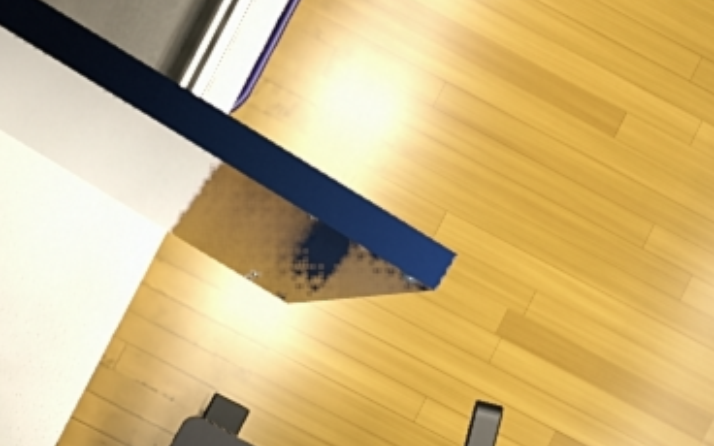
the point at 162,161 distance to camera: 3.1 ft.
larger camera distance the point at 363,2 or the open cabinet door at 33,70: The point at 363,2.
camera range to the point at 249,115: 10.0 ft.
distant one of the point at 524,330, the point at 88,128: The point at 524,330.
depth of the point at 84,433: 9.7 ft.
